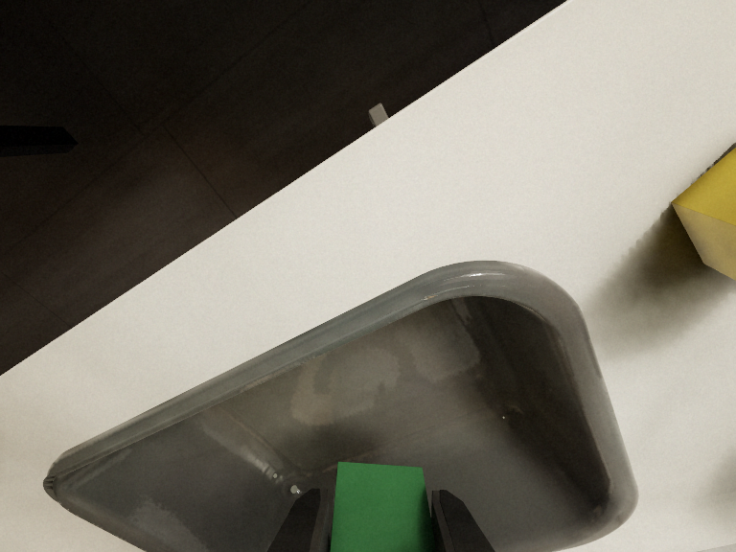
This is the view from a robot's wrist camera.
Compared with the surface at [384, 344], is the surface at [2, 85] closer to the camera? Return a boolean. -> false
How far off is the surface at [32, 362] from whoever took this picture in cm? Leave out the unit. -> 10.5
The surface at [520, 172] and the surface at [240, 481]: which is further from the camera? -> surface at [240, 481]
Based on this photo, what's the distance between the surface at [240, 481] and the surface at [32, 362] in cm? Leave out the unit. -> 15.1
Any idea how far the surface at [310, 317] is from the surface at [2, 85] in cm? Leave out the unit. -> 88.3
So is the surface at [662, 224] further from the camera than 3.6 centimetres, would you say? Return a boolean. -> true
